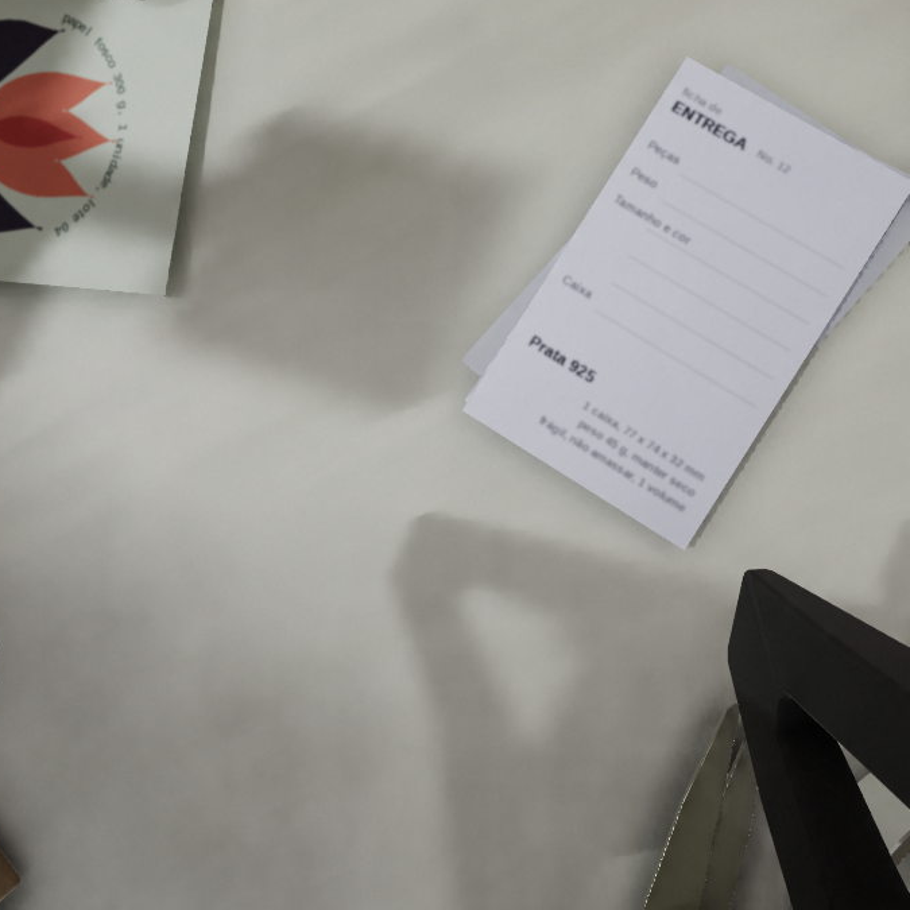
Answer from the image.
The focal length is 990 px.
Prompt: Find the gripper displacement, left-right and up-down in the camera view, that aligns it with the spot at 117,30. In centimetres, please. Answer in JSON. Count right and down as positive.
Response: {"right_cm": -5.1, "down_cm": -4.8}

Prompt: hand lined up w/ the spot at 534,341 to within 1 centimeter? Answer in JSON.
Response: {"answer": false}

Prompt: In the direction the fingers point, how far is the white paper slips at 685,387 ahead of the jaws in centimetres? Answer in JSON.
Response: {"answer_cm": 6.7}

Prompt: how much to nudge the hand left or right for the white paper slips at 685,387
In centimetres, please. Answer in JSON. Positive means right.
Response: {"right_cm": 5.8}

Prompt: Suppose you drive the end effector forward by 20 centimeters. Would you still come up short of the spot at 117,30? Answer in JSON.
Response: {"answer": false}

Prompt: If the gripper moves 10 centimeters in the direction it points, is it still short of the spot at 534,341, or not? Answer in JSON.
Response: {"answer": false}

